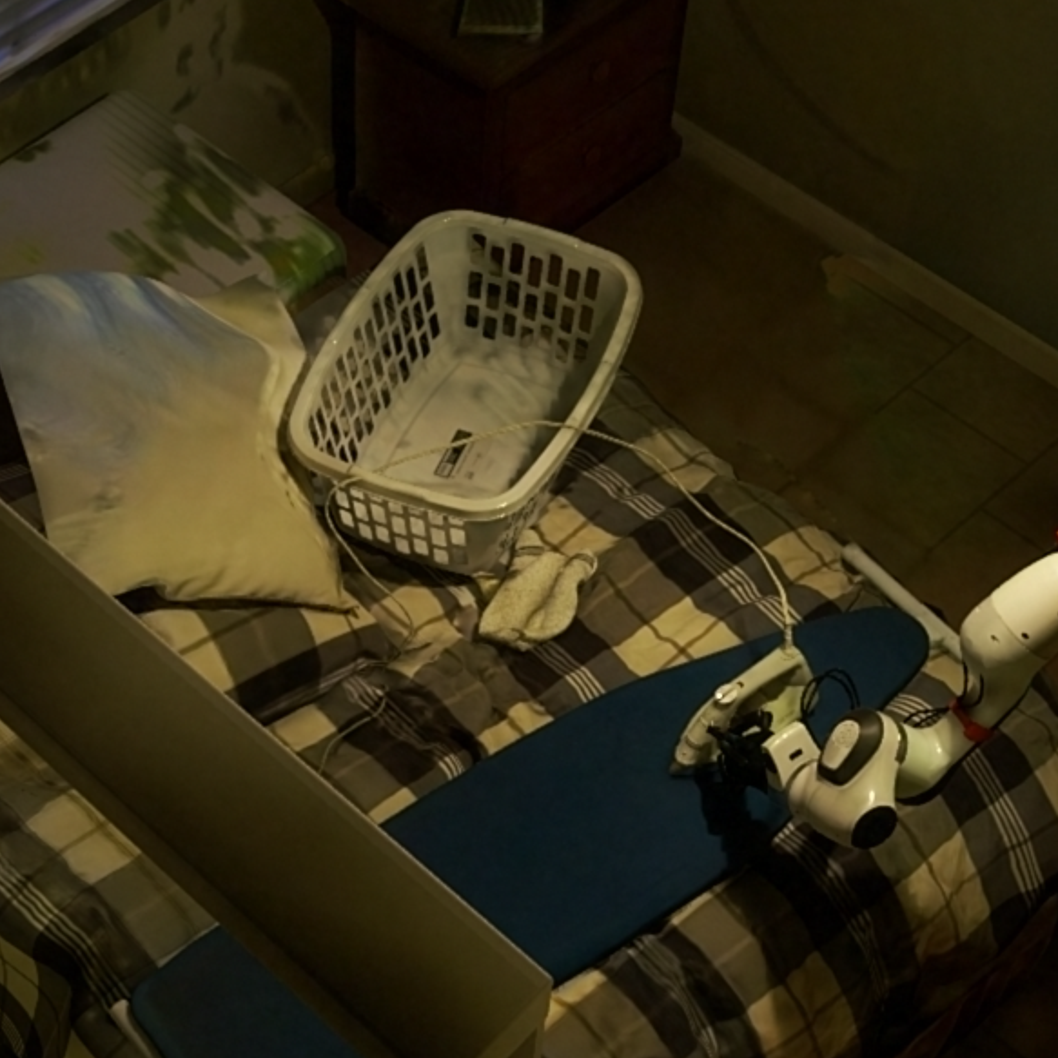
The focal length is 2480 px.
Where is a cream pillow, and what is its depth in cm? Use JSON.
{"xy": [117, 441], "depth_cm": 366.4}
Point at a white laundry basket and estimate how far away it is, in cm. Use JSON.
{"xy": [445, 529], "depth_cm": 377.8}
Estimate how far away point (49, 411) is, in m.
3.717
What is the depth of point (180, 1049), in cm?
337.0
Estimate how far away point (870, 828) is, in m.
3.231
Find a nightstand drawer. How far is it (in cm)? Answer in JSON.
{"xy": [523, 187], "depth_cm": 499.5}
